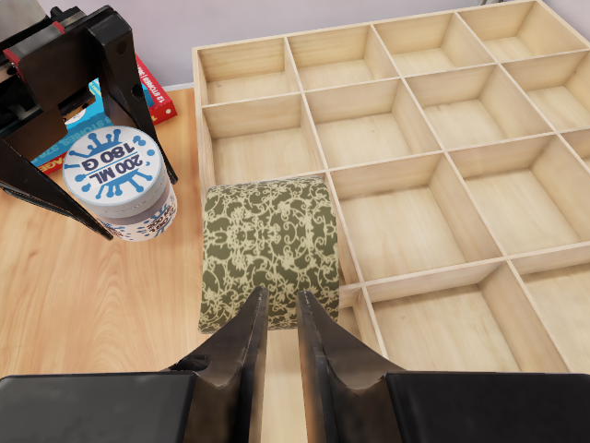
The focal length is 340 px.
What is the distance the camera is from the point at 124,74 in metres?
0.205

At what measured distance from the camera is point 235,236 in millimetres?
170

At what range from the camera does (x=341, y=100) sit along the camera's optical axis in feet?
1.242

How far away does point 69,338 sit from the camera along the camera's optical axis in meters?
0.278

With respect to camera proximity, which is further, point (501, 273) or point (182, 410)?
point (501, 273)

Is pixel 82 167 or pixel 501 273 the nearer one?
pixel 82 167

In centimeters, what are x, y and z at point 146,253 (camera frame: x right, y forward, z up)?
(-14.3, 31.9, -3.1)

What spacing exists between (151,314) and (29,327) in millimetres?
106

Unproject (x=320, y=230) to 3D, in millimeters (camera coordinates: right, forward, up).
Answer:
(13, 173, -4)

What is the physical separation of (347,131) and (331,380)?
13.94 inches

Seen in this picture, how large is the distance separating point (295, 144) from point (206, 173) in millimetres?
122

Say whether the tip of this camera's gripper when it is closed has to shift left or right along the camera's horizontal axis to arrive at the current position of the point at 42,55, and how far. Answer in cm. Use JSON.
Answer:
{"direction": "left", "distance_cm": 12.4}

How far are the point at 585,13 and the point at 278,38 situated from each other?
0.352 meters

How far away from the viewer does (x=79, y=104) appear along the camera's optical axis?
24.5 centimetres

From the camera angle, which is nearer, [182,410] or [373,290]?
[182,410]

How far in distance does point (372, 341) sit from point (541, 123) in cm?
27.2

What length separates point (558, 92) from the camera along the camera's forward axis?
423 millimetres

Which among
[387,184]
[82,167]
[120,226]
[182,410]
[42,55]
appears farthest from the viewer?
[387,184]

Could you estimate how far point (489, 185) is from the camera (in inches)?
13.89

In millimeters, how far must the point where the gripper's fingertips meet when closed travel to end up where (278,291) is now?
33

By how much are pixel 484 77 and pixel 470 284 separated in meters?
0.244

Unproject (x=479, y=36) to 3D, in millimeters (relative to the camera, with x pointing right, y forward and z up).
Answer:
(249, 472, 250)

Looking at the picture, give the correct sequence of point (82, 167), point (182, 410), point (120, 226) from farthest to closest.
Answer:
point (120, 226)
point (82, 167)
point (182, 410)

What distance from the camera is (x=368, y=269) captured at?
1.003 ft

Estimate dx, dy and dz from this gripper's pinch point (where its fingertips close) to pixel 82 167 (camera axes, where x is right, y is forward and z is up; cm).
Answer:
(-12.7, 6.4, 6.1)

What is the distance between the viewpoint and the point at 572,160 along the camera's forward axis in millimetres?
314

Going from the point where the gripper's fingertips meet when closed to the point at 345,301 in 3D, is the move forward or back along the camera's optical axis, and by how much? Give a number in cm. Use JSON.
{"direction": "forward", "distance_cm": 13.0}
